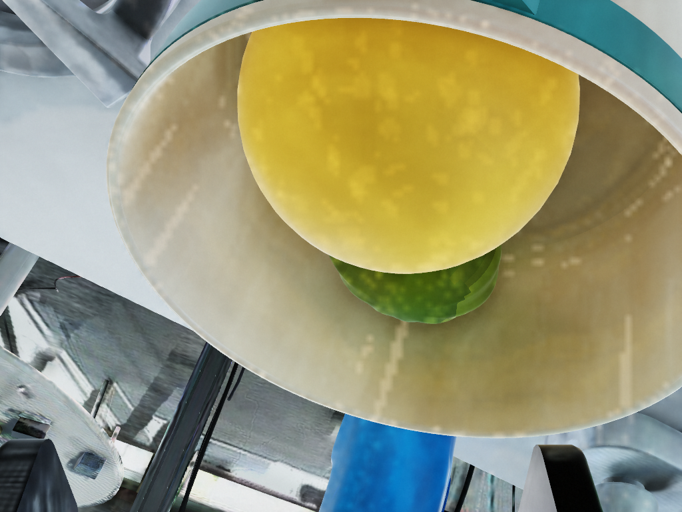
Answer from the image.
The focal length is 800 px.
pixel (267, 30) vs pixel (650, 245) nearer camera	pixel (267, 30)
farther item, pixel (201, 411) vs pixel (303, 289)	pixel (201, 411)
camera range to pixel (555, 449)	0.109 metres
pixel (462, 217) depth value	0.136 metres
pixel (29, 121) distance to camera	0.287 metres
